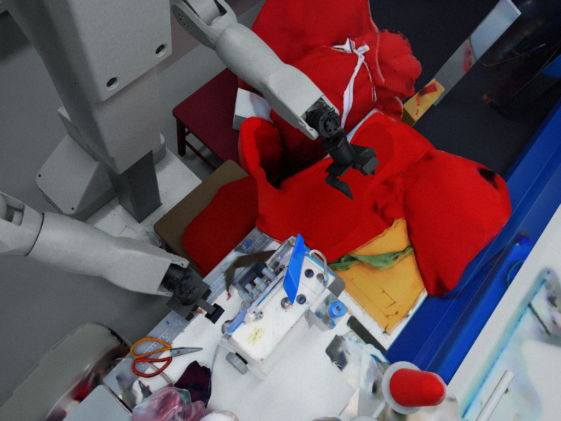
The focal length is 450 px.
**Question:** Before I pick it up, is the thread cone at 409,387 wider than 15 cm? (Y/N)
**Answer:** N

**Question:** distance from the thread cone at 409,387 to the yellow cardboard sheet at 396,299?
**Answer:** 59.7 cm

